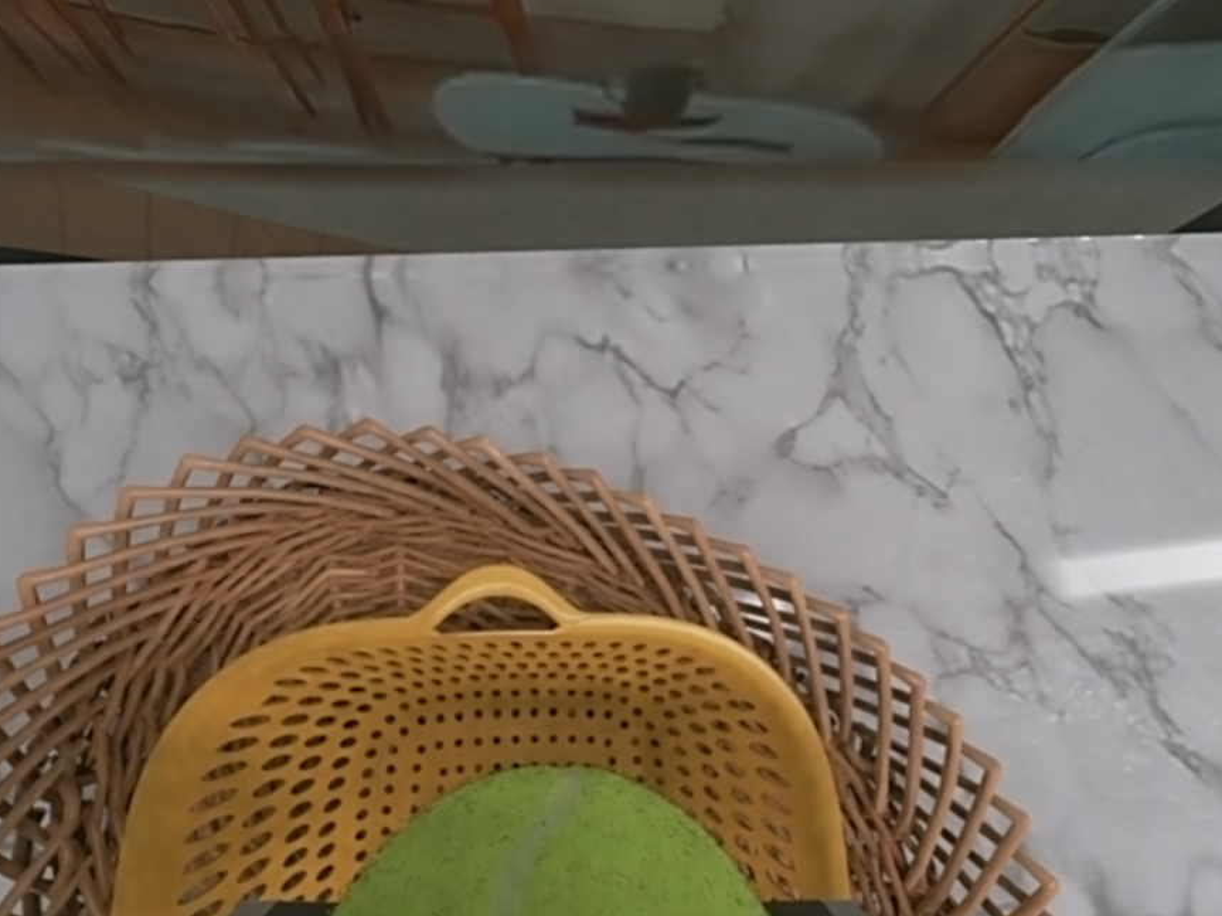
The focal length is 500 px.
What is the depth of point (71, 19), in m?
0.39
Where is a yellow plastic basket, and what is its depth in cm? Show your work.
Position in the image: (231, 690)
Edge pixels: (131, 803), (807, 713)
Span in pixels = sqrt((807 - 131)**2 + (803 - 713)**2) = 682 px
Actual span ~ 15.3 cm
Distance from the camera = focal length * actual span / span in pixels = 500 * 15.3 / 682 = 11.2 cm
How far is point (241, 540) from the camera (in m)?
0.16
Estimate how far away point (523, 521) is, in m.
0.17
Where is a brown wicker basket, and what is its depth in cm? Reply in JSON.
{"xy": [493, 530], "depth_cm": 17.4}
